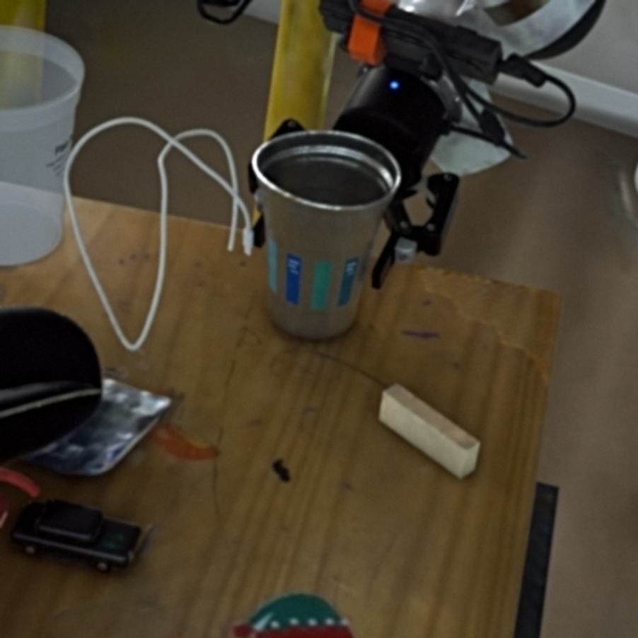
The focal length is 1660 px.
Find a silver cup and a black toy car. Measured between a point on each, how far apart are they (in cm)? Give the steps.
Silver cup: pixel (337, 227), depth ≈ 110.2 cm
Black toy car: pixel (68, 541), depth ≈ 97.1 cm
Offset in the image plane ≈ 24.3 cm
Depth offset = 110.2 - 97.1 = 13.1 cm
Distance = √(offset in the image plane² + depth offset²) = √(24.3² + 13.1²) = 27.6 cm
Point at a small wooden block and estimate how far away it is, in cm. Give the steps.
Position in the image: (404, 407)
Edge pixels: (382, 396), (475, 464)
Size in pixels = √((475 - 382)² + (464 - 396)²) = 115 px
True size ≈ 7.8 cm
Distance = focal length × true size / size in pixels = 1660 × 7.8 / 115 = 112.6 cm
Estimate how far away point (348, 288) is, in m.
1.153
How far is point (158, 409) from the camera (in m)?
1.061
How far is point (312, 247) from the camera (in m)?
1.115
